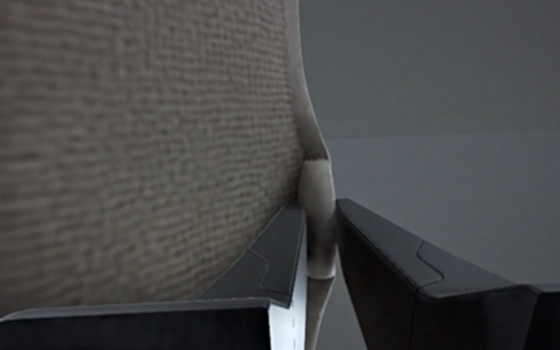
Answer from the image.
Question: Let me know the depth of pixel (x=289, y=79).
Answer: ~106mm.

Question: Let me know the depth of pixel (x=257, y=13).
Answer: ~95mm.

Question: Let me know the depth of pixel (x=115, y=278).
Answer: ~65mm.

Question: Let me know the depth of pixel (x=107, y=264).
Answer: ~64mm.

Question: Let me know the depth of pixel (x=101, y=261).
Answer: ~63mm.

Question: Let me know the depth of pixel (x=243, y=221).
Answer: ~92mm.

